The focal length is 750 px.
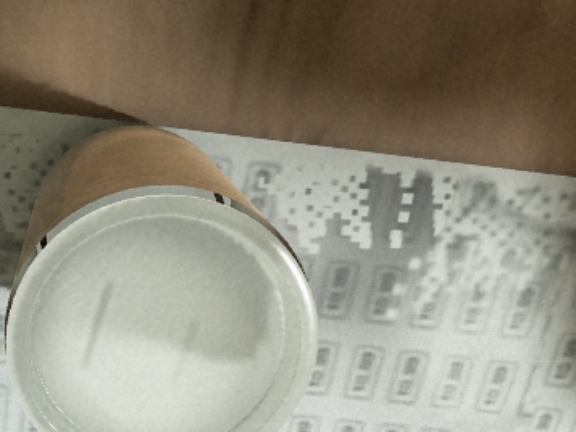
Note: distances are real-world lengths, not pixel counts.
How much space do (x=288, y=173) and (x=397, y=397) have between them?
0.307ft

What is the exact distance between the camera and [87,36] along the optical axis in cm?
22.8

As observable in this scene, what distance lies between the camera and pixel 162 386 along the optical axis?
0.160 meters

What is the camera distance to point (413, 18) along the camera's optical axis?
0.831 feet

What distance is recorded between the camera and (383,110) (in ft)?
0.846

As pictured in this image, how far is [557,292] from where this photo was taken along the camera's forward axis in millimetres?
288

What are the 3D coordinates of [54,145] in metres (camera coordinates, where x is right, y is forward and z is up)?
(-0.073, 0.231, 0.023)

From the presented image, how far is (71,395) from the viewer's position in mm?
155

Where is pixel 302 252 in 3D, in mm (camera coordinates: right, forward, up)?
(3, 261, -13)

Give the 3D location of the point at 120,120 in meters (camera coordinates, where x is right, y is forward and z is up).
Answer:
(-0.053, 0.236, 0.030)

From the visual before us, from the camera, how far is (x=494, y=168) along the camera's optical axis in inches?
10.65

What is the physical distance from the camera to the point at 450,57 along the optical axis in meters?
0.259

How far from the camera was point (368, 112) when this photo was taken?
25.7 cm
